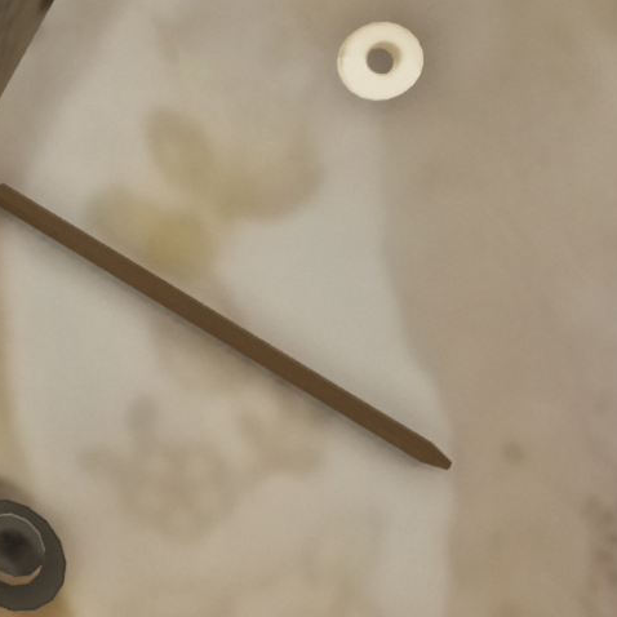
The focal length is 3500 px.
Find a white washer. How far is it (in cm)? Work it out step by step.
Location: (391, 35)
Edge pixels: (351, 90), (410, 31)
Apparent size = sqrt((410 - 351)^2 + (90 - 31)^2) = 83 px
True size: about 1.3 cm
Distance = focal length * true size / apparent size = 3500 * 1.3 / 83 = 54.8 cm
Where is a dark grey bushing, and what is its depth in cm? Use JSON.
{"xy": [14, 540], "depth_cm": 48.6}
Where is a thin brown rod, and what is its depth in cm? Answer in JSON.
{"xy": [181, 301], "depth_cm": 51.0}
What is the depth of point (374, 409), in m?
0.507
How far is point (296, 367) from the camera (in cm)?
50.8
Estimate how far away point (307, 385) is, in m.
0.508
